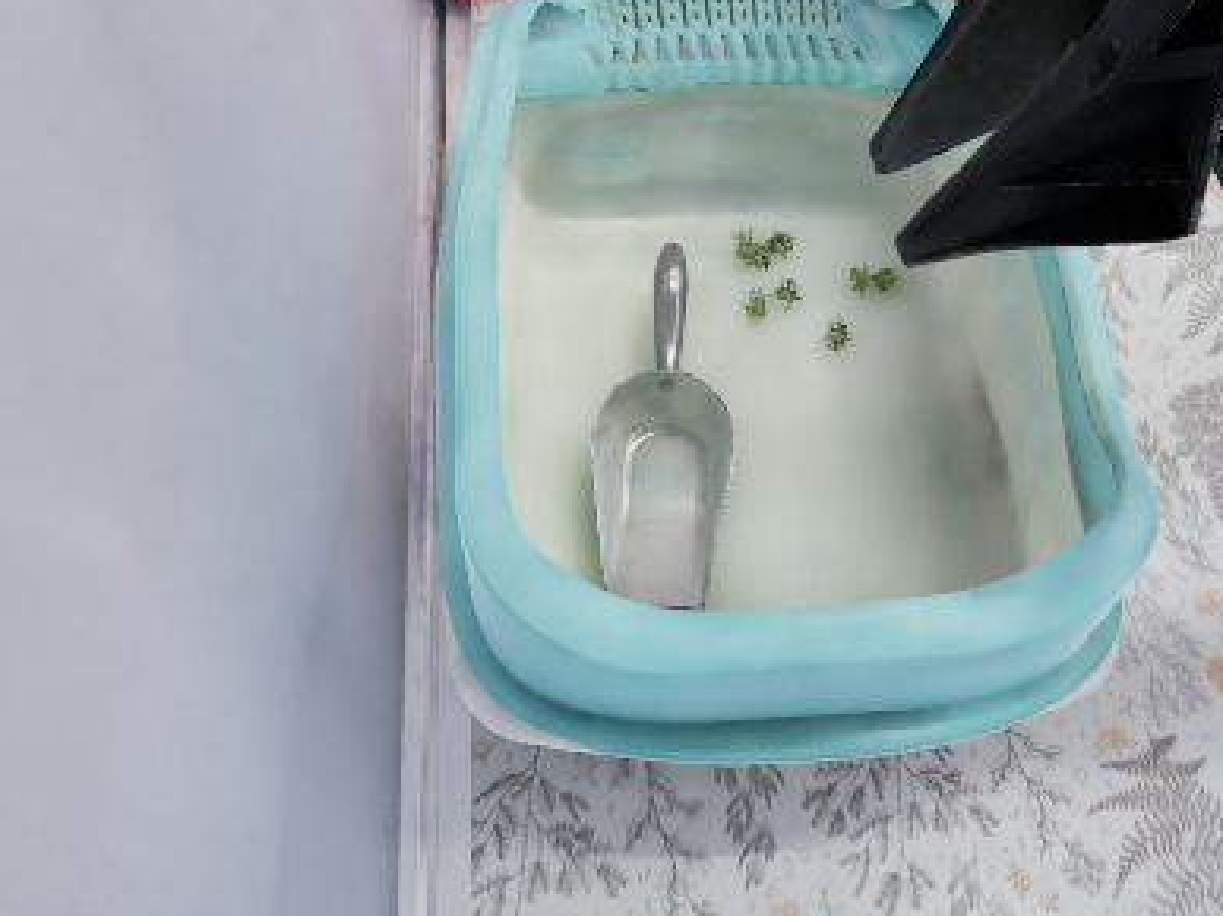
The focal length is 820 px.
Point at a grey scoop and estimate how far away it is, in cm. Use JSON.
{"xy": [646, 469], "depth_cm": 50.0}
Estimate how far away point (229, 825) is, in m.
0.276
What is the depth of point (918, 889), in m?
0.429
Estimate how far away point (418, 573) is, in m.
0.487
